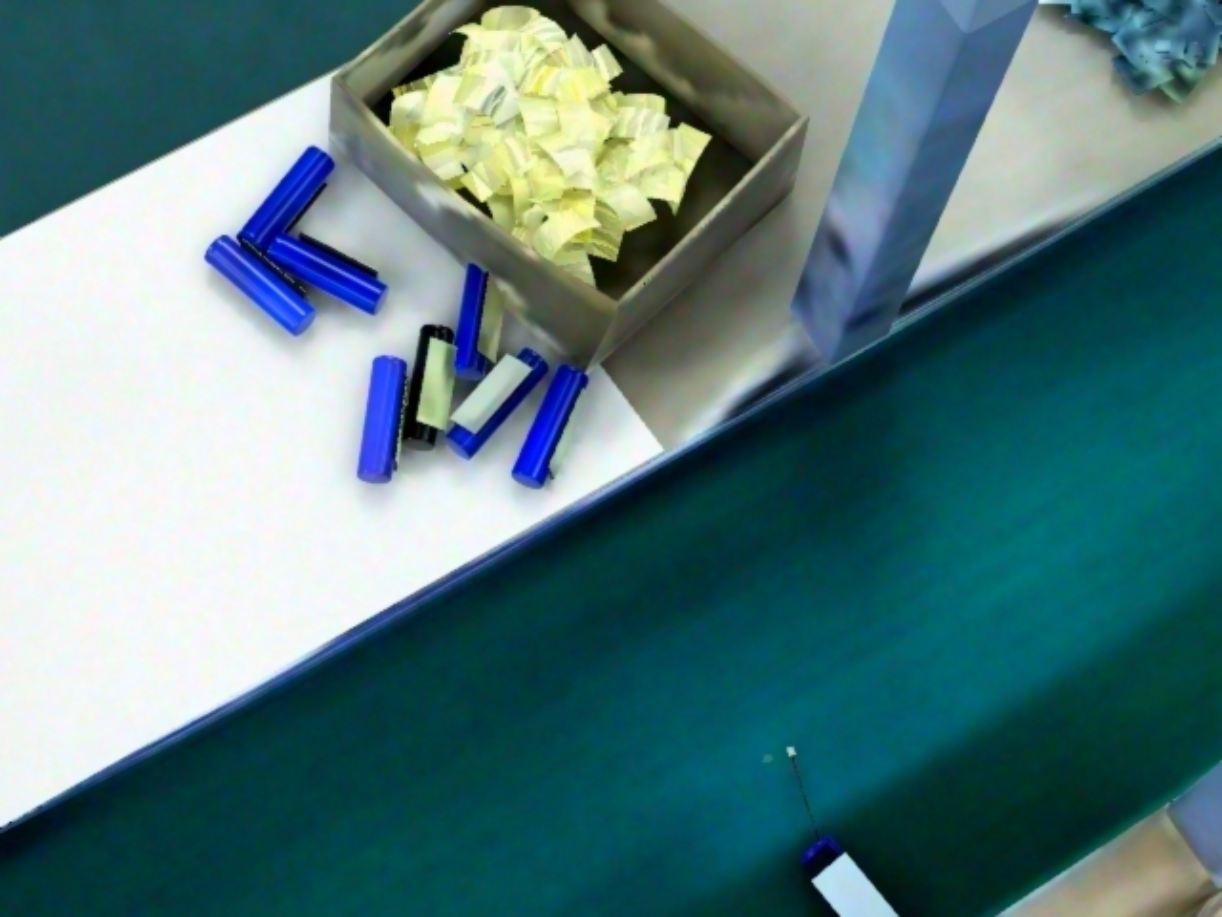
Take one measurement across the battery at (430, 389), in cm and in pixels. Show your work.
Actual span: about 7.0 cm
Edges: (420, 450), (441, 324)
Span in pixels = sqrt((441 - 420)^2 + (450 - 324)^2) = 128 px
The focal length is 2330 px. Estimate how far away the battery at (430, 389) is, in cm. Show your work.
Depth = focal length * actual span / span in pixels = 2330 * 7.0 / 128 = 127.4 cm
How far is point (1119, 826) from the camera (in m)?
1.20
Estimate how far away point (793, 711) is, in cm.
121.5
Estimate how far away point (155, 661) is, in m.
1.20
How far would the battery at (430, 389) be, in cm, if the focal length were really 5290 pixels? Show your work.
Depth = focal length * actual span / span in pixels = 5290 * 7.0 / 128 = 289.3 cm
